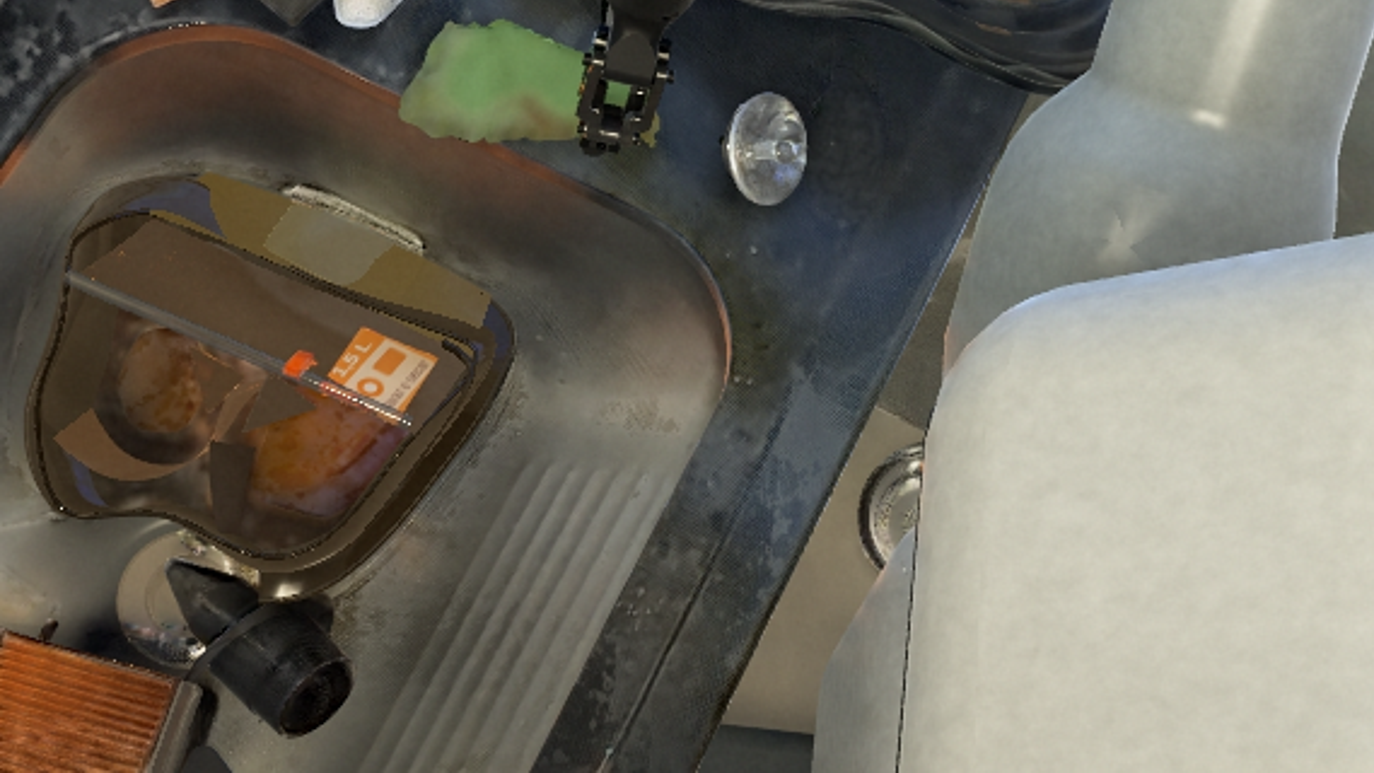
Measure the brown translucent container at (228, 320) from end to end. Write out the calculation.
Actual size: about 24.2 cm
Edge pixels: (58, 291), (446, 466)
Size in the image = sqrt((446 - 58)^2 + (466 - 291)^2) = 426 px
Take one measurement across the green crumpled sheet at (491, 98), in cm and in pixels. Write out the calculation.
Actual size: about 6.4 cm
Edge pixels: (491, 24), (491, 142)
Size in the image = 142 - 24 = 118 px
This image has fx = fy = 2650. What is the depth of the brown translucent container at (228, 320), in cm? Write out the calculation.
Distance = focal length * actual size / size in the image = 2650 * 24.2 / 426 = 150.5 cm
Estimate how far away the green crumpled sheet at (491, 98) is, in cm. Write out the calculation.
Distance = focal length * actual size / size in the image = 2650 * 6.4 / 118 = 143.7 cm
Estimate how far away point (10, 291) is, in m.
1.445
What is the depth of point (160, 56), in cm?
142.5
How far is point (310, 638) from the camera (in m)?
1.448
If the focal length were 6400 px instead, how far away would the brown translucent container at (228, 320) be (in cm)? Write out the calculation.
Distance = focal length * actual size / size in the image = 6400 * 24.2 / 426 = 363.6 cm
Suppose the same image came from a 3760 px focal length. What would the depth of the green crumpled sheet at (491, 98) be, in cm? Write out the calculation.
Distance = focal length * actual size / size in the image = 3760 * 6.4 / 118 = 203.9 cm
